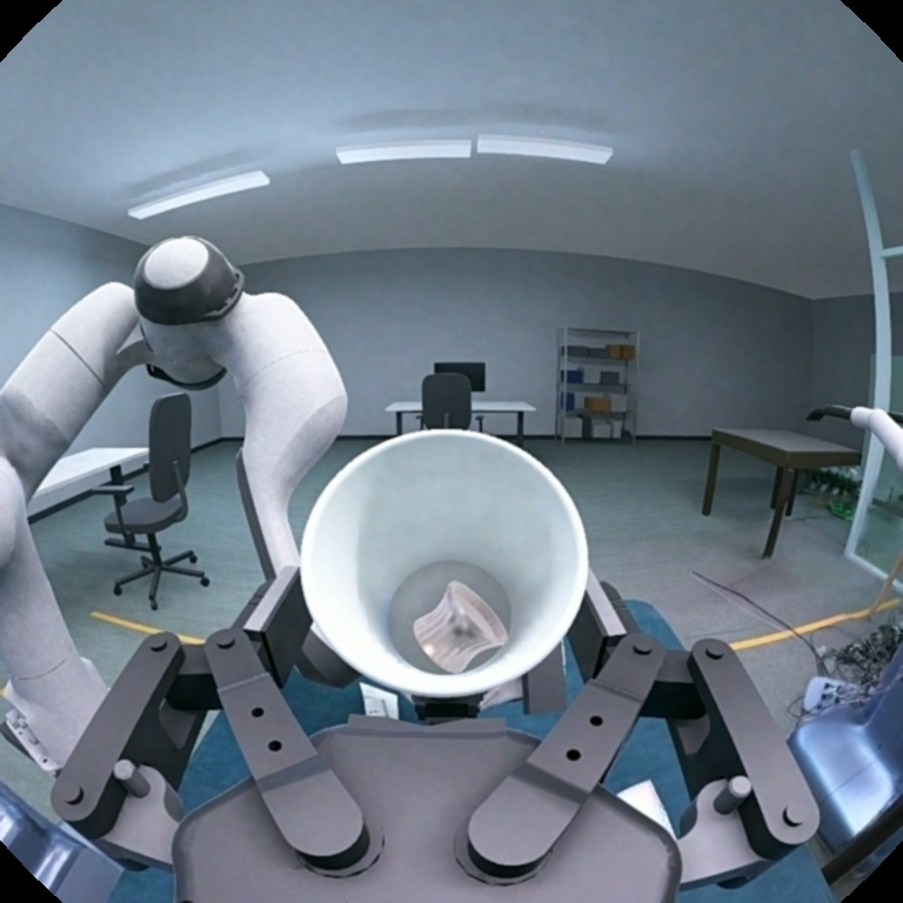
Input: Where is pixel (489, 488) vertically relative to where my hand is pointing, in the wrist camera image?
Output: Up 3.2 cm.
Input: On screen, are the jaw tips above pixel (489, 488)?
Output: No.
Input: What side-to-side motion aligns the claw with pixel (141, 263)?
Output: Left 29.5 cm.
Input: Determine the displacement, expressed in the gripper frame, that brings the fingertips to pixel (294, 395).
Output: Left 14.3 cm, up 3.3 cm, forward 24.9 cm.
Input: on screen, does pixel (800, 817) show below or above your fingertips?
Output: Below.
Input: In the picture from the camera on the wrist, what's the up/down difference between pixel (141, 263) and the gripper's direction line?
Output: Up 17.8 cm.
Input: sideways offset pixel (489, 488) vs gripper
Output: Right 1.7 cm.
